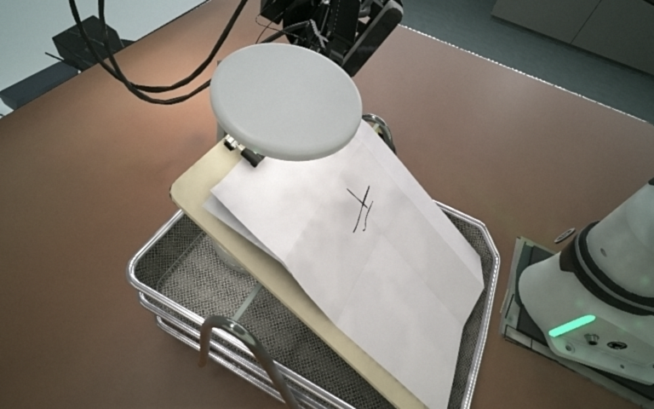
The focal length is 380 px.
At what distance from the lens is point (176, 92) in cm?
79.5

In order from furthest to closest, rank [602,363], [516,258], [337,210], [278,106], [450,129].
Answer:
[450,129]
[516,258]
[602,363]
[337,210]
[278,106]

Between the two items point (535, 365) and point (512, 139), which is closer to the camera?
point (535, 365)

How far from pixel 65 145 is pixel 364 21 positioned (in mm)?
811

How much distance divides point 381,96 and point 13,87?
89.9 cm

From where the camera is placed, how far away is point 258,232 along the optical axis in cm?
27.8

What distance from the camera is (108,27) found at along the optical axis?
1.11 metres

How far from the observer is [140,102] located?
0.76 m

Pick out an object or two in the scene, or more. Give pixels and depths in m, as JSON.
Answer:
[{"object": "white desk lamp", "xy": [318, 120], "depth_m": 0.277}]

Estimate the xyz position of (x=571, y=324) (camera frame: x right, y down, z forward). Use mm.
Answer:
(341, 167, 534)

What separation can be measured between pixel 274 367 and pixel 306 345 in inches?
3.81

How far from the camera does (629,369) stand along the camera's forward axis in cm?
55.4

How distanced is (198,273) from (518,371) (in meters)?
0.47

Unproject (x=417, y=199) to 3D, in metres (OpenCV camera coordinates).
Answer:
(0.099, -0.005, 0.418)

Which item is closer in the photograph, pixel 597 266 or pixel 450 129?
pixel 597 266

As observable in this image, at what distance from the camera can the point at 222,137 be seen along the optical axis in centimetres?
34.8

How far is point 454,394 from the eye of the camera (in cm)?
38.6

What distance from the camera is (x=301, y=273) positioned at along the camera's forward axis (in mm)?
292
